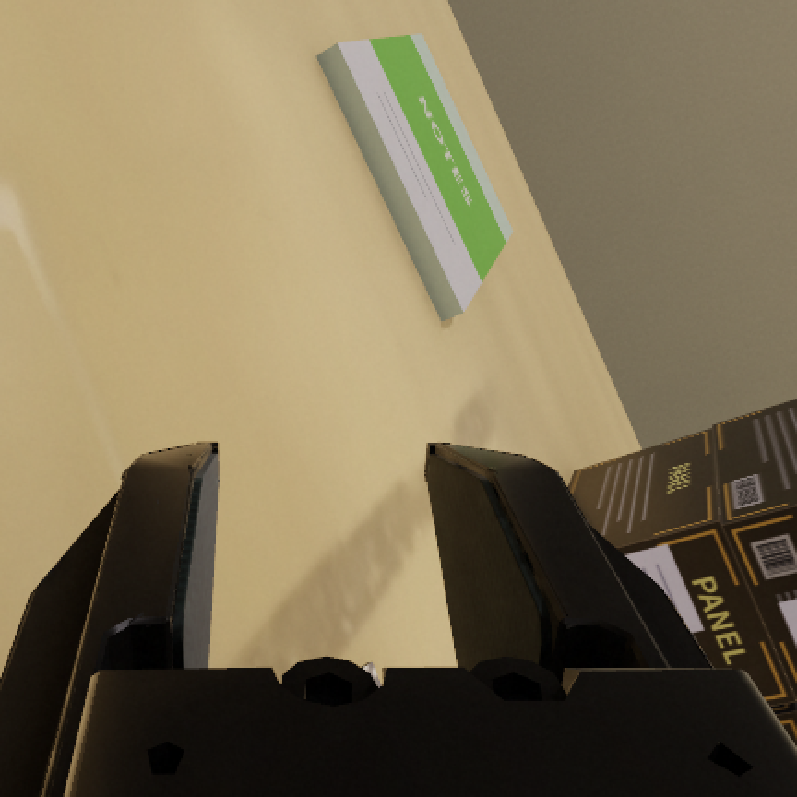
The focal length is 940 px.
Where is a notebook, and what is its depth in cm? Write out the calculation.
Location: (427, 190)
Edges: (366, 40), (481, 283)
Span in the image = sqrt((481 - 366)**2 + (283 - 40)**2) = 269 px
Real span ~ 14.9 cm
Distance from the camera = focal length * real span / span in the image = 940 * 14.9 / 269 = 52.1 cm
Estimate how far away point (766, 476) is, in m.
0.469
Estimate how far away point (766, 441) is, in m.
0.515
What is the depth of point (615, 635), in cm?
7.7
